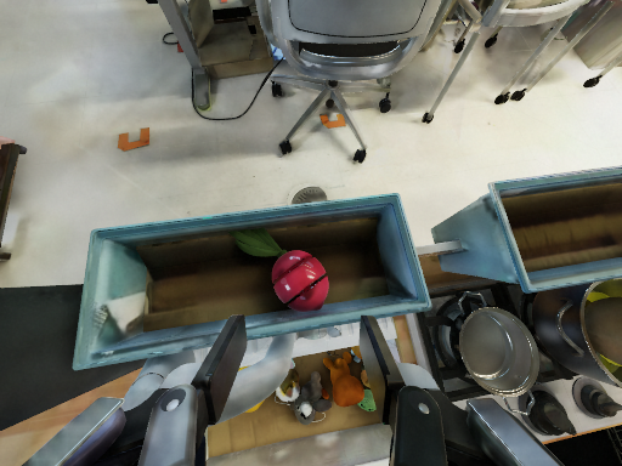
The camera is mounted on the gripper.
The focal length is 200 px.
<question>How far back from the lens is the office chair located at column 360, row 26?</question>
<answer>About 54.0 centimetres.</answer>
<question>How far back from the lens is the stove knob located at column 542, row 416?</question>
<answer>About 26.0 centimetres.</answer>
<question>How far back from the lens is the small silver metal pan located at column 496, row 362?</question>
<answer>About 26.8 centimetres.</answer>
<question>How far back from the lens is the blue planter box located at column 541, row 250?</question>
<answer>About 20.6 centimetres.</answer>
